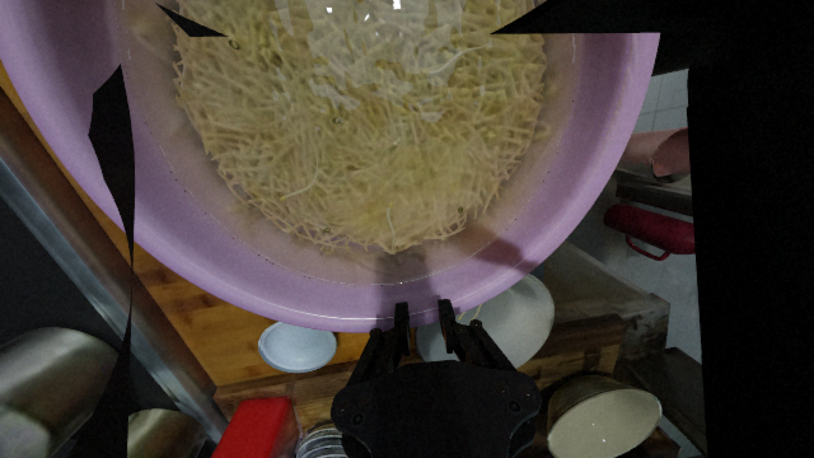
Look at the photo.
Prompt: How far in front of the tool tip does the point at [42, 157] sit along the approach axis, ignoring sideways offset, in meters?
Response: The point at [42, 157]: 0.107 m.

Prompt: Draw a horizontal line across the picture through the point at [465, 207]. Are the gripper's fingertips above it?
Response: No.

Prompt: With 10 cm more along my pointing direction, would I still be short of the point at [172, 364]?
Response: No

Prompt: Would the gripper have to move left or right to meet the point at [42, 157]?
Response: Left, I think.

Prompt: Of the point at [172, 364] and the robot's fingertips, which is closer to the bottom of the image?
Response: The point at [172, 364] is nearer the bottom of the image than the robot's fingertips.

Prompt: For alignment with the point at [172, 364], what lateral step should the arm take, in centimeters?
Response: Something like 31.4 cm to the left.

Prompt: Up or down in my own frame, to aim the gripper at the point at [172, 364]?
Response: In the gripper's own frame, pointing straight at the point at [172, 364] requires the gripper to move down.

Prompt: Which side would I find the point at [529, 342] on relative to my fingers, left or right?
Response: Pretty sure it's right.

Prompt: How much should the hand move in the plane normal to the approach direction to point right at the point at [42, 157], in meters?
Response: Go 0.359 m to the left and 0.092 m up.

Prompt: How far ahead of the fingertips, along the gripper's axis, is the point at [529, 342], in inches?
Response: It's 3.4 in.

